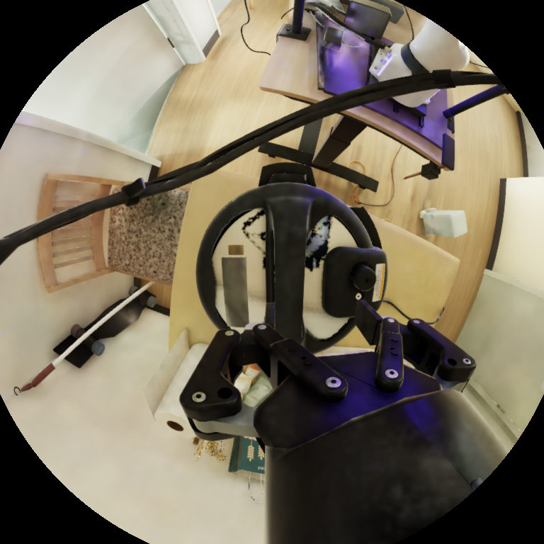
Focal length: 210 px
Between the pale box at pixel (432, 219) and the long white pole at pixel (93, 329), what's closest to the camera? Reply in plain English.
Answer:
Between the pale box at pixel (432, 219) and the long white pole at pixel (93, 329), the lens is nearest to the long white pole.
Who is nearer to the camera, pixel (97, 231) or pixel (396, 139)? Reply in plain English.
Answer:
Looking at pixel (97, 231) and pixel (396, 139), the camera sits closer to pixel (396, 139).
Quick check: how far is the pale box at pixel (432, 219) from pixel (396, 139) (millimetres)? Reply in plain English.
Answer:
The 3D distance between the pale box at pixel (432, 219) and pixel (396, 139) comes to 968 mm.
Which is farther from the spot the photo was taken from, pixel (301, 307) or pixel (194, 406)? Reply in plain English.
Answer:
In terms of distance to the camera, between pixel (301, 307) and pixel (194, 406) the larger belongs to pixel (301, 307).
Need the farther of pixel (246, 154) and pixel (77, 304) from the camera. Reply in plain English.
Answer:
Between pixel (77, 304) and pixel (246, 154), the one that lies farther from the camera is pixel (246, 154).
How far from the long white pole at pixel (93, 329) is pixel (97, 231) (millimetres)? Reply in plain English.
Answer:
The distance from pixel (97, 231) to the long white pole at pixel (93, 329) is 451 mm.
